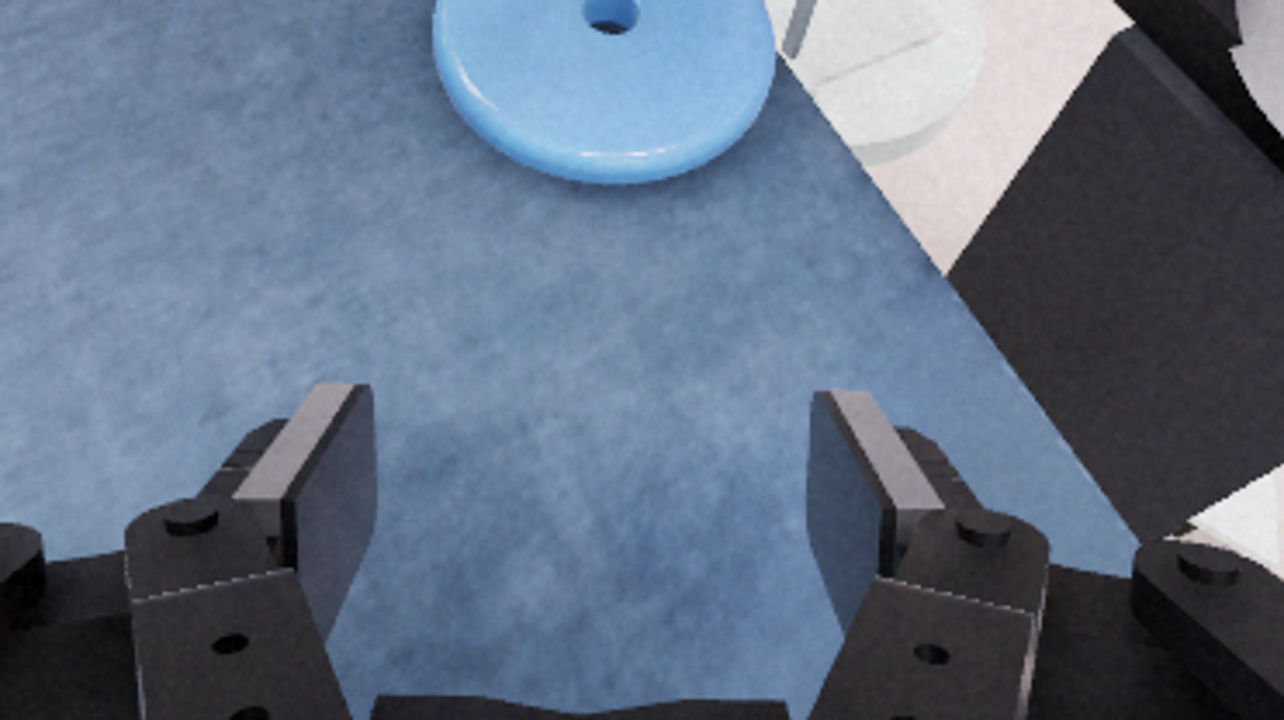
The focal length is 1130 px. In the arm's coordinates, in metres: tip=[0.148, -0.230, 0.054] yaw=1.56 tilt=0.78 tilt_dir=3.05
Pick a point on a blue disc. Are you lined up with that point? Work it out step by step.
Blue disc: pixel (614, 129)
Spot straight below the gripper: (547, 658)
Offset right in the picture ≈ 0.013 m
Offset up in the picture ≈ 0.143 m
Picture right, in the arm's axes = (cos(yaw), sin(yaw)) = (cos(1.56), sin(1.56)) = (0.011, 1.000)
Picture up, in the arm's axes = (-sin(yaw), cos(yaw)) = (-1.000, 0.011)
Move = offset right · picture right + offset up · picture up = 0.013 · (0.011, 1.000) + 0.143 · (-1.000, 0.011) = (-0.143, 0.015) m
Goal = tip + move = (0.148, -0.230) + (-0.143, 0.015) = (0.005, -0.215) m
Distance to move = √((-0.143)² + 0.015²) = 0.144 m
Lined up (within 0.02 m)? 0.144 ≥ 0.02, so no
